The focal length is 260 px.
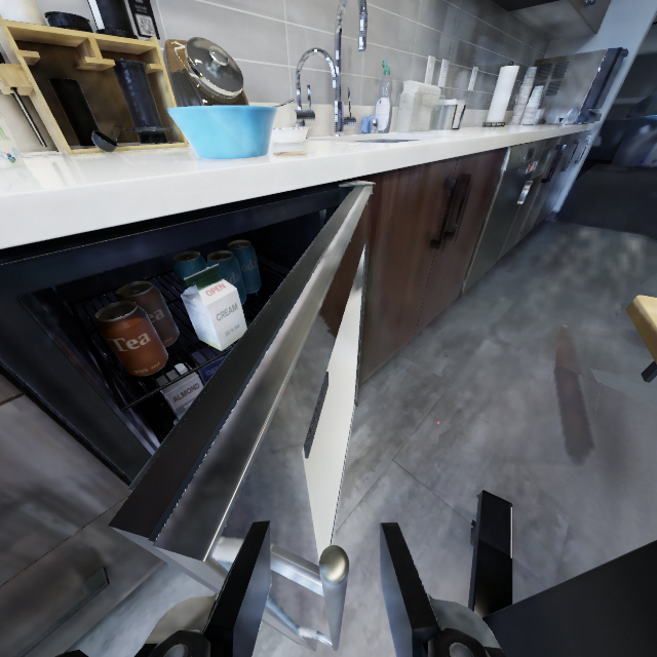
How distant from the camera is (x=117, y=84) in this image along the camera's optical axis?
636 mm

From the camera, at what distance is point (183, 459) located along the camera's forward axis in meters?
0.103

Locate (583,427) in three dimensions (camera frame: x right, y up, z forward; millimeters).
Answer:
(954, -371, 985)

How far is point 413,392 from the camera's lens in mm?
1127

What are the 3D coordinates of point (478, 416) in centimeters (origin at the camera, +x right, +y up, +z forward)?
(58.9, -34.4, 103.1)

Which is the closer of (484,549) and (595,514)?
(484,549)

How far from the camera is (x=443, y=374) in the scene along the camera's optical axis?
1.206 metres

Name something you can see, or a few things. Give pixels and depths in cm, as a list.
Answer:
- dishwasher (528, 156): 130.0 cm
- black coffee scoop (107, 143): 54.9 cm
- mini fridge door (243, 419): 11.4 cm

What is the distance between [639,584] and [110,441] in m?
0.635

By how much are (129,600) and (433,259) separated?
136.0 cm

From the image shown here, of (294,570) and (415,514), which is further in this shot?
(415,514)

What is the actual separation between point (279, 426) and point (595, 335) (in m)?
1.928

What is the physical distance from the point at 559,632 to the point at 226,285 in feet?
2.122

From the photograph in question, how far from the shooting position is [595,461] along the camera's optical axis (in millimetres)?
887

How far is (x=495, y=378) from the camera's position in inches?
46.51

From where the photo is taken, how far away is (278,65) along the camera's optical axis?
89.2 centimetres

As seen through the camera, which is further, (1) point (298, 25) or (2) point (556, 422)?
(2) point (556, 422)

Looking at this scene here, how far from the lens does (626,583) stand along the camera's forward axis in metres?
0.244
